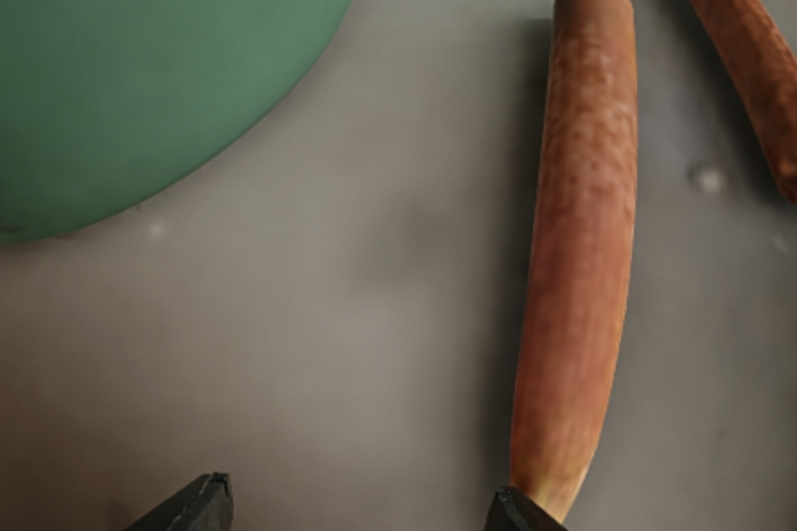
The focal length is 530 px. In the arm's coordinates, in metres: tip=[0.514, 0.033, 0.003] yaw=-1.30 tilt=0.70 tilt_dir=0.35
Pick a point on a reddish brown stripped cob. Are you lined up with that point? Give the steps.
Reddish brown stripped cob: pixel (598, 149)
Spot straight below the gripper: (368, 493)
Gap right in the picture ≈ 0.056 m
Gap up in the picture ≈ 0.085 m
Picture right, in the arm's axes = (cos(yaw), sin(yaw)) = (cos(-1.30), sin(-1.30)) = (0.267, -0.964)
Picture up, in the arm's axes = (-sin(yaw), cos(yaw)) = (0.964, 0.267)
Move = gap right · picture right + gap up · picture up = 0.056 · (0.267, -0.964) + 0.085 · (0.964, 0.267) = (0.097, -0.031) m
Target = tip + move = (0.514, 0.033) + (0.097, -0.031) = (0.611, 0.002) m
Distance to move = √(0.097² + (-0.031)²) = 0.102 m
Lined up (within 0.02 m)? 0.102 ≥ 0.02, so no
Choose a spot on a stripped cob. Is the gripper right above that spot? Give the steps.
Stripped cob: pixel (767, 60)
Spot straight below the gripper: (368, 493)
Gap right in the picture ≈ 0.132 m
Gap up in the picture ≈ 0.136 m
Picture right, in the arm's axes = (cos(yaw), sin(yaw)) = (cos(-1.30), sin(-1.30)) = (0.267, -0.964)
Picture up, in the arm's axes = (-sin(yaw), cos(yaw)) = (0.964, 0.267)
Move = gap right · picture right + gap up · picture up = 0.132 · (0.267, -0.964) + 0.136 · (0.964, 0.267) = (0.166, -0.091) m
Target = tip + move = (0.514, 0.033) + (0.166, -0.091) = (0.680, -0.058) m
Distance to move = √(0.166² + (-0.091)²) = 0.189 m
Lined up (within 0.02 m)? 0.189 ≥ 0.02, so no
